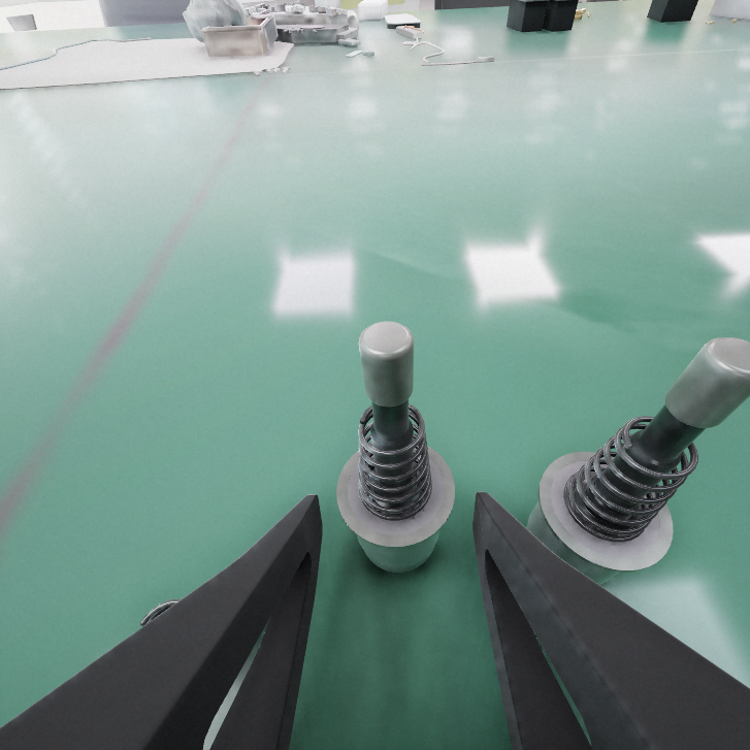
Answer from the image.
Prompt: How far ahead of the fingertips is the point at (31, 424), measured along the gripper's pointing direction in cm? Format: JSON
Response: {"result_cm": 5.4}

Prompt: How far ahead of the fingertips is the point at (690, 307), measured along the gripper's pointing direction in cm? Format: JSON
Response: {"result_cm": 11.3}

Prompt: How far ahead of the fingertips is the point at (651, 355), measured along the gripper's pointing direction in cm? Format: JSON
Response: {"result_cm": 8.2}

